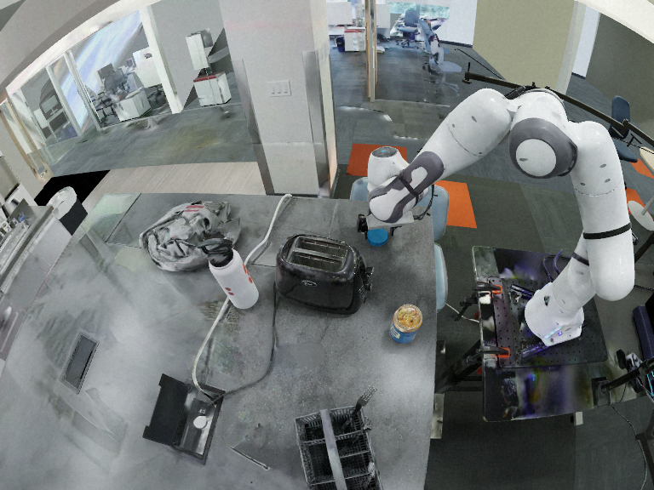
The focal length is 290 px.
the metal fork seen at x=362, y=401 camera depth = 55 cm
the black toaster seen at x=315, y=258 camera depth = 78 cm
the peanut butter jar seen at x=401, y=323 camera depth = 69 cm
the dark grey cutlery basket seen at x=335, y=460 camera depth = 41 cm
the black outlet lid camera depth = 64 cm
